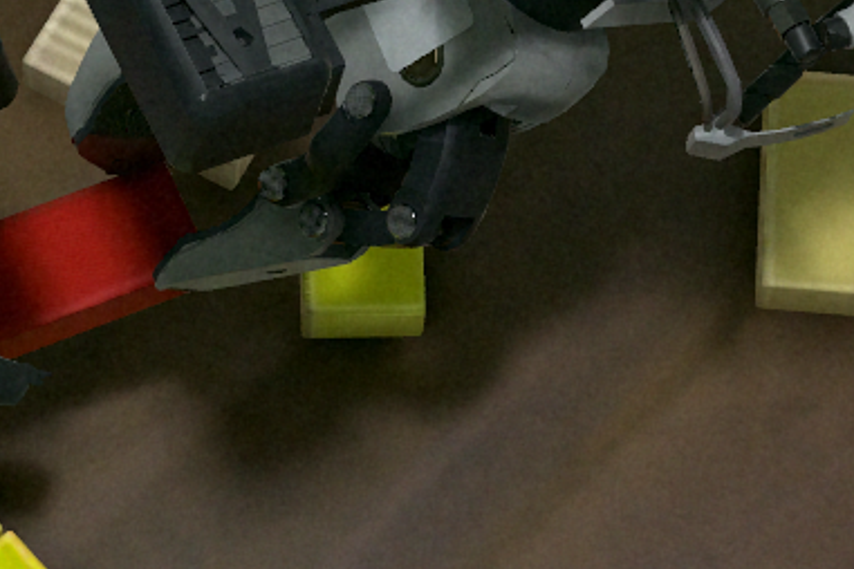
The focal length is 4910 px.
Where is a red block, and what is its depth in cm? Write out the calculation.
Position in the image: (10, 281)
Opposite edges: (43, 204), (90, 329)
Apparent size = √((90 - 43)² + (329 - 204)²) = 134 px
Physical size ≈ 3.1 cm
Depth = focal length × physical size / apparent size = 4910 × 3.1 / 134 = 113.6 cm
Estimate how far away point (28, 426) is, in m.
1.186
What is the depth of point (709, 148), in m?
1.083
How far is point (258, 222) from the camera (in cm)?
111.2
